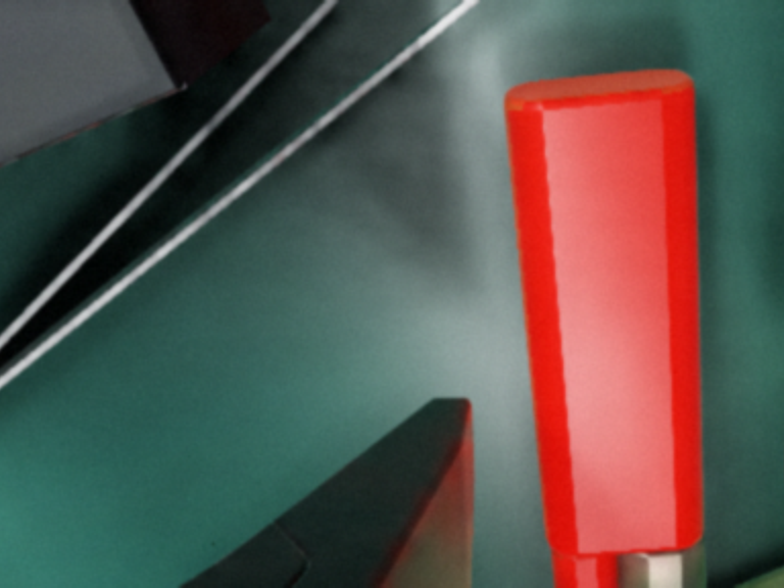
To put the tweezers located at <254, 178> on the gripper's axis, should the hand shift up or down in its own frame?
Up

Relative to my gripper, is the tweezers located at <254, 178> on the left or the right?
Left

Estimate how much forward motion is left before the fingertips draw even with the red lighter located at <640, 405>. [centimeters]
1.2 cm

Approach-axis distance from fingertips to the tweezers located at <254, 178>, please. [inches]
0.5 in

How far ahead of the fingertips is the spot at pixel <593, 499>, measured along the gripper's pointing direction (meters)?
0.012 m

